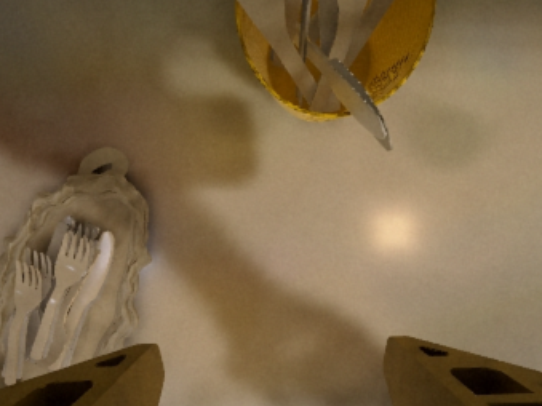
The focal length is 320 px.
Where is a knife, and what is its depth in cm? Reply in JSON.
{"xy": [96, 277], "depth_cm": 29.4}
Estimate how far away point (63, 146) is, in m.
0.275
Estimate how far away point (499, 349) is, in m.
0.314
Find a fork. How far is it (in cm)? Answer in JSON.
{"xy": [24, 301], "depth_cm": 27.7}
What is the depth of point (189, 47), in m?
0.250
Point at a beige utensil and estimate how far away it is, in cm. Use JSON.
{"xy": [263, 0], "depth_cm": 15.3}
